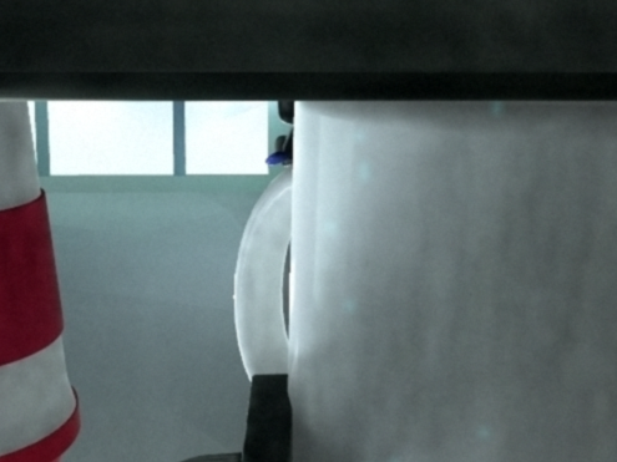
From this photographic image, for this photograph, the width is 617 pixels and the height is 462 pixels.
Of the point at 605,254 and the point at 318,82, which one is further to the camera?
the point at 605,254

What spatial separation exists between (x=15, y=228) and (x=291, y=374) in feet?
0.649

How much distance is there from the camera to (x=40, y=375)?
0.331 meters

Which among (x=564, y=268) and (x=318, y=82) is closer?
(x=318, y=82)

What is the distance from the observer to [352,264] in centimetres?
12.5

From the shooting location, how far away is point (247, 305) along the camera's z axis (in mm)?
183

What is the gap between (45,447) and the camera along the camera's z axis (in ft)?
1.085

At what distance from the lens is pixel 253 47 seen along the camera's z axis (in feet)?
0.186

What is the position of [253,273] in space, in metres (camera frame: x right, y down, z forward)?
(-0.011, 0.009, 0.181)

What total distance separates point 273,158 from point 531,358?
151.3 cm

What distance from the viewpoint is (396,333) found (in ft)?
0.399

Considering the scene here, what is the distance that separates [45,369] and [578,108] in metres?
0.270

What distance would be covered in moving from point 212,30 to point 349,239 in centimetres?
7.1

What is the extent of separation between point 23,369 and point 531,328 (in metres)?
0.251

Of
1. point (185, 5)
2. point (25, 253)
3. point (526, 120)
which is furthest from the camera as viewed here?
point (25, 253)

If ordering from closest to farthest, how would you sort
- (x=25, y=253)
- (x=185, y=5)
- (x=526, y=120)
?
(x=185, y=5) < (x=526, y=120) < (x=25, y=253)

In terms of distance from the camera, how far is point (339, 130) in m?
0.123

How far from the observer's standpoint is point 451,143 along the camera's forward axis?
0.112m

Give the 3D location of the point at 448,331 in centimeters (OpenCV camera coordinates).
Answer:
(1.9, 1.4, 11.8)

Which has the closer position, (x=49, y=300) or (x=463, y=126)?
(x=463, y=126)

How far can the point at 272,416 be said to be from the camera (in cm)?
14.3

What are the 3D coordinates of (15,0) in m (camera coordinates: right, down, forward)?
(-0.019, -0.015, 0.055)
